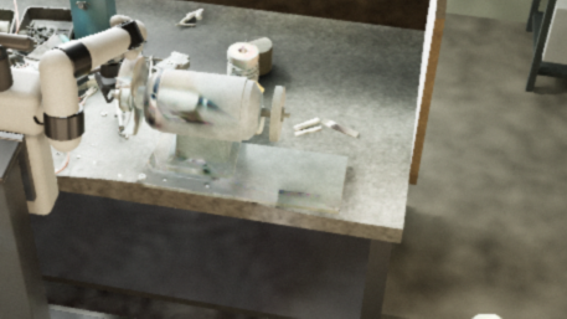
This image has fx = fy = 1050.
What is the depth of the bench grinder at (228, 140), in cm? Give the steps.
Physical span ≈ 33.3 cm
Edges: (221, 197), (238, 77)
Span in pixels = sqrt((238 - 221)^2 + (197 - 77)^2) = 121 px
Depth = focal length * physical span / span in pixels = 1050 * 33.3 / 121 = 289.0 cm
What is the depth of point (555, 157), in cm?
413.5
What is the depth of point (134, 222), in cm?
359.6
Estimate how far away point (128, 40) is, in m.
2.575
